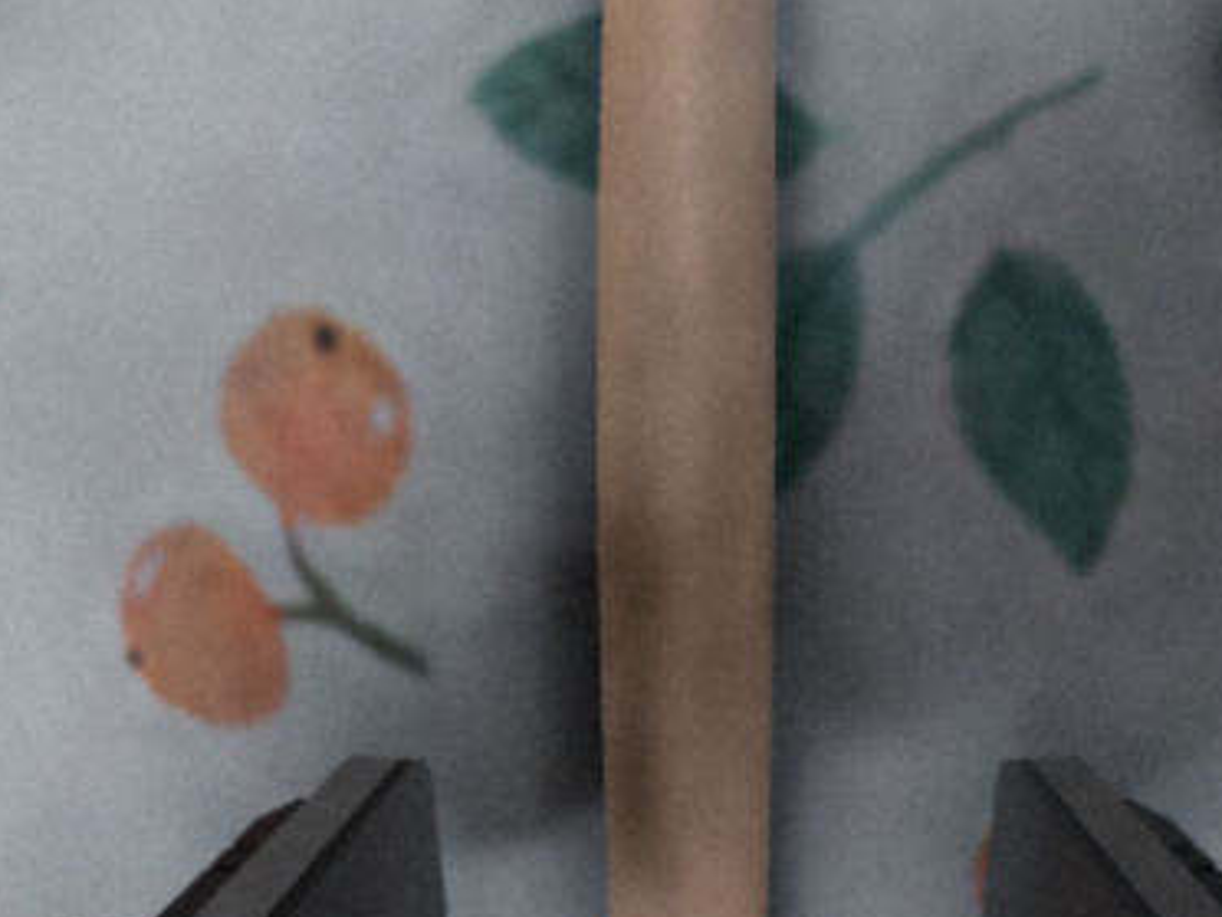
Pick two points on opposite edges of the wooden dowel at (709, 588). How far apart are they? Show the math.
True span: about 1.5 cm
Edges: (601, 588), (771, 588)
Span in the image = 771 - 601 = 170 px
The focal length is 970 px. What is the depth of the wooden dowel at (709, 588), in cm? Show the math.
Depth = focal length * true span / span in the image = 970 * 1.5 / 170 = 8.6 cm
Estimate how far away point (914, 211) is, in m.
0.096
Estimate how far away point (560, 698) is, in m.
0.102
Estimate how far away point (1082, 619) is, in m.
0.101
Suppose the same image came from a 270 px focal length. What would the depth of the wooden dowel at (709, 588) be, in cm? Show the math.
Depth = focal length * true span / span in the image = 270 * 1.5 / 170 = 2.4 cm
